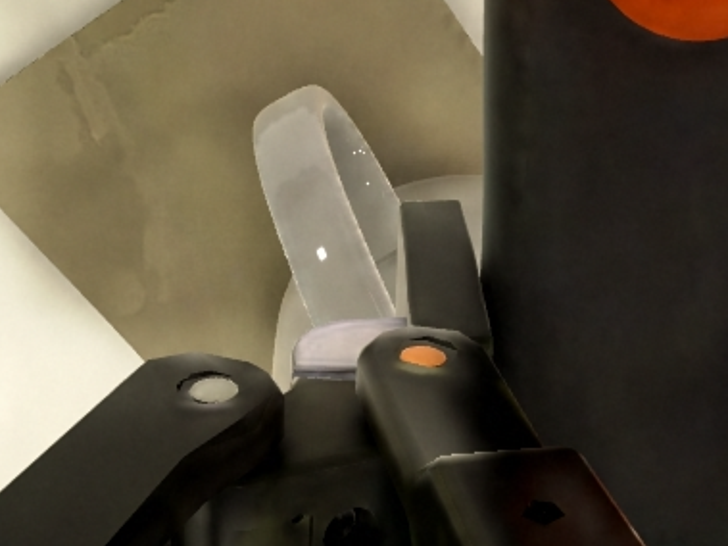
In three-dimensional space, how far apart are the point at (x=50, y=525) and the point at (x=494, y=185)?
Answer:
Approx. 0.061 metres
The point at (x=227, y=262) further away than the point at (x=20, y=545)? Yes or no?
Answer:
Yes
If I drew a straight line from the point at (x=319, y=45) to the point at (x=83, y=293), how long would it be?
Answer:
Approx. 0.082 metres
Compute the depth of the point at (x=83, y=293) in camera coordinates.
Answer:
Approx. 0.333 metres
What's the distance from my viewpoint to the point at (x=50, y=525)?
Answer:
Approx. 0.100 metres
